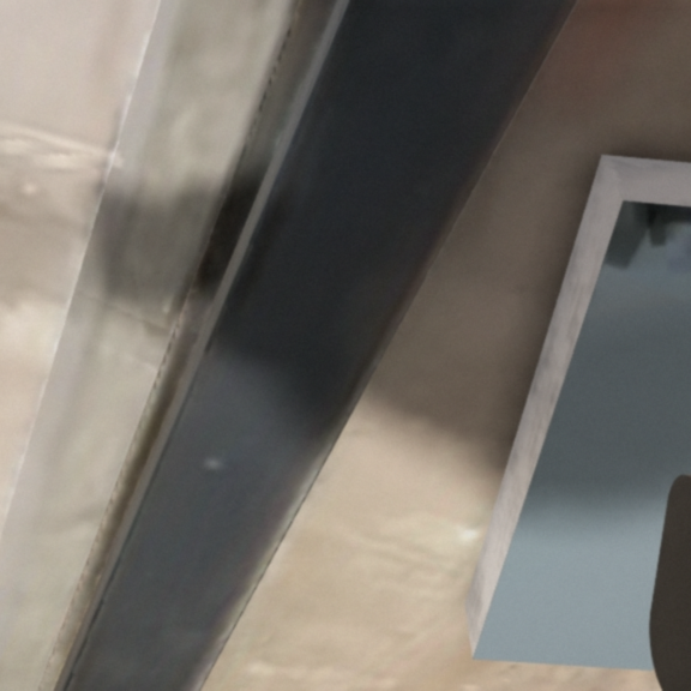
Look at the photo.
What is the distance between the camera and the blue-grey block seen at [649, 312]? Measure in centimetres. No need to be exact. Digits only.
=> 22
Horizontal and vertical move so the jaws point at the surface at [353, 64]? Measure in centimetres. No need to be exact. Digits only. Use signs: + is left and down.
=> (-1, -3)
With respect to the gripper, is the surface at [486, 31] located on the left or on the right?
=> right
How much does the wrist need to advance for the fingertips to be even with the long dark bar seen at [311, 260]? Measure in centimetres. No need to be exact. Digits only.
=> 11
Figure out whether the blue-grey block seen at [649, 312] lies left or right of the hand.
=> right
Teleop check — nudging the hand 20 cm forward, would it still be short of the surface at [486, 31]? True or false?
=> false
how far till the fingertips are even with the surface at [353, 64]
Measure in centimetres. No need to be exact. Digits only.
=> 10
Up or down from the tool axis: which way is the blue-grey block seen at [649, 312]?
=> down
